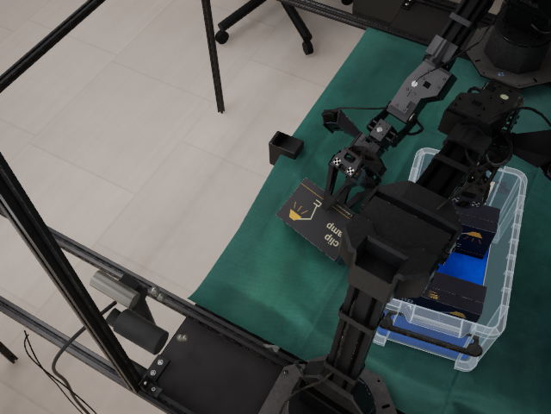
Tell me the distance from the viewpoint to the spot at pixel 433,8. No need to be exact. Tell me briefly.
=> About 150 cm from the camera.
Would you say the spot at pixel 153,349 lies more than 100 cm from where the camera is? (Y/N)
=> N
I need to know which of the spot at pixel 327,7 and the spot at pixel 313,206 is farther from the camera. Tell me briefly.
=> The spot at pixel 327,7, I'd say.
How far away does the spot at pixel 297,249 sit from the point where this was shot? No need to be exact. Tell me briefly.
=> 112 cm from the camera.
